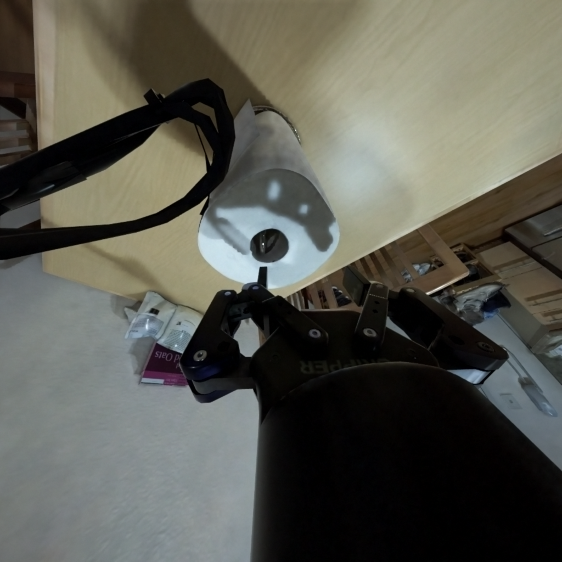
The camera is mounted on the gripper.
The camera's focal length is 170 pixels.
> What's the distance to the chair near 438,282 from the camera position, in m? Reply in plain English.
0.564 m from the camera.
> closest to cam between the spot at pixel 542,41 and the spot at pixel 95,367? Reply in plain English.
Should be the spot at pixel 542,41.
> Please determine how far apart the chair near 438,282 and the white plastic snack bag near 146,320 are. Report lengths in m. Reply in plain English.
Estimated: 1.077 m.
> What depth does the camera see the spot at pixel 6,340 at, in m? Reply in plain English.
That's 0.505 m.
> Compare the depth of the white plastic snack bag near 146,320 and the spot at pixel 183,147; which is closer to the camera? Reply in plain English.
Going with the spot at pixel 183,147.
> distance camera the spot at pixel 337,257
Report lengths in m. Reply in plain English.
That's 0.583 m.
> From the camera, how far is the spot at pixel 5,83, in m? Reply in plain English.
Estimated at 0.360 m.
